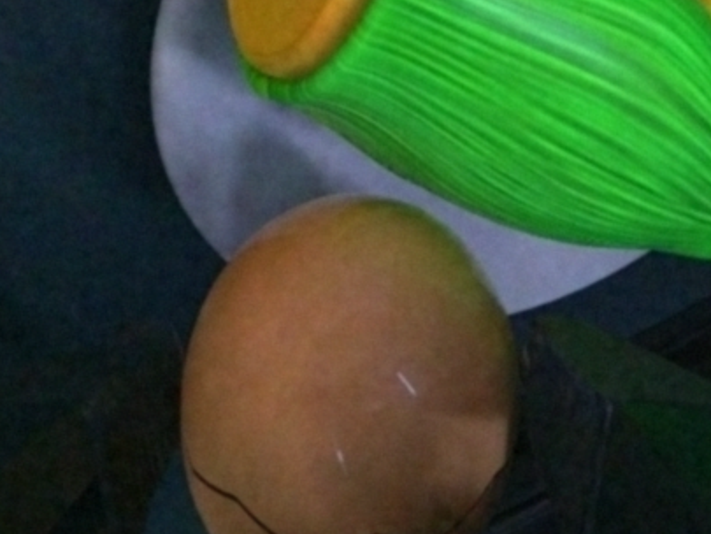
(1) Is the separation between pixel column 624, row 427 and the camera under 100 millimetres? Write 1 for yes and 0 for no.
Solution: 1
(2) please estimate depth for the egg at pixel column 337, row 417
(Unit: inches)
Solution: 3.5
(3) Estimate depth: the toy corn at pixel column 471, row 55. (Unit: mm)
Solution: 75
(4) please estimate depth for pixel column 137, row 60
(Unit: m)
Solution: 0.118
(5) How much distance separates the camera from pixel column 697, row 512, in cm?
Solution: 6.6
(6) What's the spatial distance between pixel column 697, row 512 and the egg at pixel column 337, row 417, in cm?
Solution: 3.5
